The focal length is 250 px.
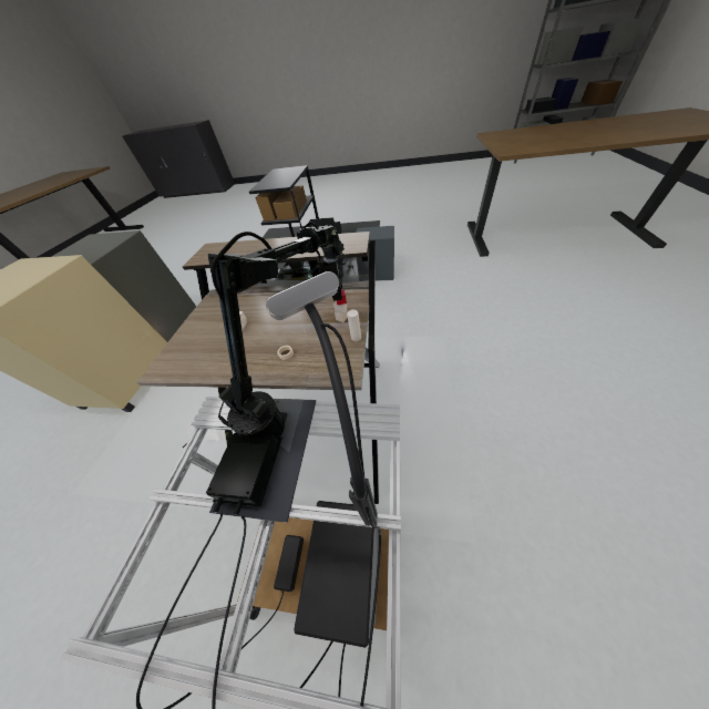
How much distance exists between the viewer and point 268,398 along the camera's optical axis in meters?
0.534

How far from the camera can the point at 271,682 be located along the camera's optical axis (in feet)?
1.129

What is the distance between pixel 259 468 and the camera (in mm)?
469

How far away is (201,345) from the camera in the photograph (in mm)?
787

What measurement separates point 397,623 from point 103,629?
480 mm

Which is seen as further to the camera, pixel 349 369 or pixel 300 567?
pixel 300 567

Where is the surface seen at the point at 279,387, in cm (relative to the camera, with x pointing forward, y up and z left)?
(65.6, -8.5, 19.5)

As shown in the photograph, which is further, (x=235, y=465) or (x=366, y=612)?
(x=366, y=612)

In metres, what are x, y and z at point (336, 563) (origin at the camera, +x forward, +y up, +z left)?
(0.597, -0.496, 0.043)

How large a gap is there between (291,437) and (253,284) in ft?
1.093

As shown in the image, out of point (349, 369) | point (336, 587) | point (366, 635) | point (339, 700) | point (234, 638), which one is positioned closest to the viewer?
point (349, 369)

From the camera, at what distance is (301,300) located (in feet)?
0.947

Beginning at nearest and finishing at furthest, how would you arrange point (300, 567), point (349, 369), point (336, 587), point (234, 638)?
point (349, 369)
point (234, 638)
point (336, 587)
point (300, 567)

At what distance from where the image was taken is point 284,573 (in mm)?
802

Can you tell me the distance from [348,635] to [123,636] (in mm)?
411

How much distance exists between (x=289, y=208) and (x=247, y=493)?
200.9 centimetres

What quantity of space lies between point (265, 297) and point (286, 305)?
69.6cm

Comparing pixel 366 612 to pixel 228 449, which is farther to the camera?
pixel 366 612

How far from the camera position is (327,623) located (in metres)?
0.535

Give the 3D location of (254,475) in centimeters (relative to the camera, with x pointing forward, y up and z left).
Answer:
(46.1, -22.2, 18.4)

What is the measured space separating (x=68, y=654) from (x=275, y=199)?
7.586 feet

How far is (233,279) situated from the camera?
0.385 m

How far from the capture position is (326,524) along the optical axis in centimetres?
65.0
